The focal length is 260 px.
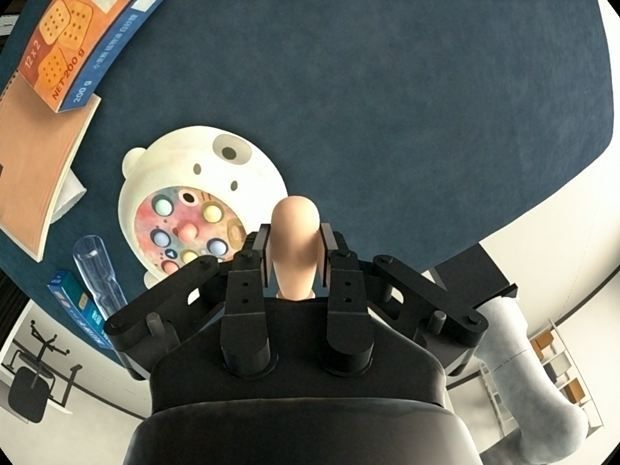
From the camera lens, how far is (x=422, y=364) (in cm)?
6.0

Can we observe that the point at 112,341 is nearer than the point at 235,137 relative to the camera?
Yes

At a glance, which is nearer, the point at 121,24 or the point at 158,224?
the point at 121,24

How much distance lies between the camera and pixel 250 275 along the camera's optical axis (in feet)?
0.293

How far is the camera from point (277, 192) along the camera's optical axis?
0.262 meters

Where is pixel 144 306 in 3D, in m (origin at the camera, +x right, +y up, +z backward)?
(-0.058, -0.026, -0.076)

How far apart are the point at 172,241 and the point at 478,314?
0.283m

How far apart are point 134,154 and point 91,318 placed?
1.324 ft

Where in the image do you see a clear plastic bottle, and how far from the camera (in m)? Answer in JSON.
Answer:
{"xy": [102, 284], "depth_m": 0.303}

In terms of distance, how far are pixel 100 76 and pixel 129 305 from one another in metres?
0.258

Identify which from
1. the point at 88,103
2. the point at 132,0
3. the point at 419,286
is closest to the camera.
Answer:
the point at 419,286

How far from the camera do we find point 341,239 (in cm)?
14.3

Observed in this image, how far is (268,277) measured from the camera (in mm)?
132

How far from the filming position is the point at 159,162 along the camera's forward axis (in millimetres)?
216

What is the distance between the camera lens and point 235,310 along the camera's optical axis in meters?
0.072

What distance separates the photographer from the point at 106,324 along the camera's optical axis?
0.210 ft

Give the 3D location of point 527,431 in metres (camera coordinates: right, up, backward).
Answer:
(0.376, -0.344, -0.238)

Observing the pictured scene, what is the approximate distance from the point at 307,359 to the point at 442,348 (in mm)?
45
